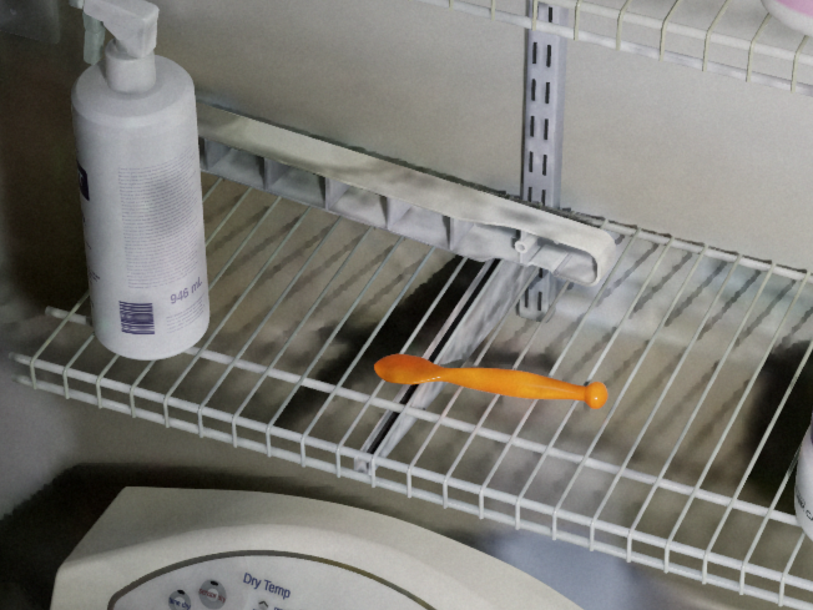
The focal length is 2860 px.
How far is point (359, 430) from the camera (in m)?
2.322
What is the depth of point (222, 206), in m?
2.236
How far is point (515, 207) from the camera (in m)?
2.013
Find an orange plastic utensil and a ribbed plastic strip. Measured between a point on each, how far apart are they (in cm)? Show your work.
Orange plastic utensil: pixel (413, 369), depth ≈ 191.3 cm
Ribbed plastic strip: pixel (294, 169), depth ≈ 210.3 cm
Gap across the image ≈ 16.5 cm
Depth gap = 210.3 − 191.3 = 19.0 cm
Total distance = √(gap across the image² + depth gap²) = √(16.5² + 19.0²) = 25.2 cm
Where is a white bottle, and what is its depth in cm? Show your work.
Position in the image: (136, 181)
Edge pixels: (81, 202), (201, 194)
Span in the image = √((201 − 81)² + (202 − 194)²) = 120 px
True span ≈ 7.9 cm
Depth = focal length × true span / span in the image = 2860 × 7.9 / 120 = 188.3 cm
